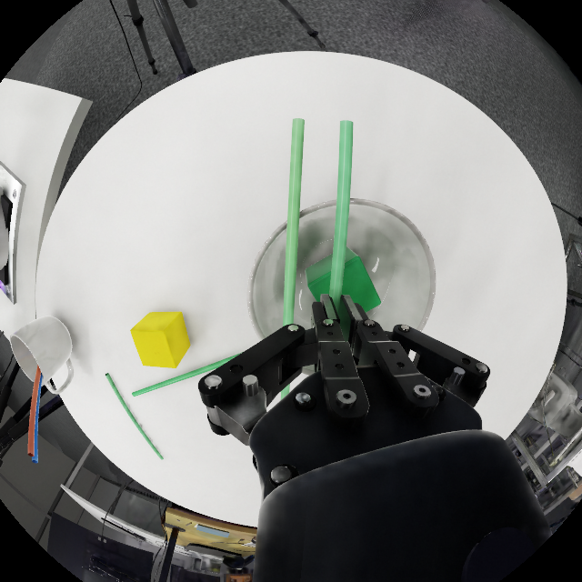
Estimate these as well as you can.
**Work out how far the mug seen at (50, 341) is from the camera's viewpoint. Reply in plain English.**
23.5 centimeters from the camera.

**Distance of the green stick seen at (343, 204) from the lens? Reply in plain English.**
About 13.5 centimeters from the camera.

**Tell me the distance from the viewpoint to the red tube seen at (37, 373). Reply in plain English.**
About 19.8 centimeters from the camera.

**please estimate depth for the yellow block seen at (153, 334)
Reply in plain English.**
About 23.0 centimeters.

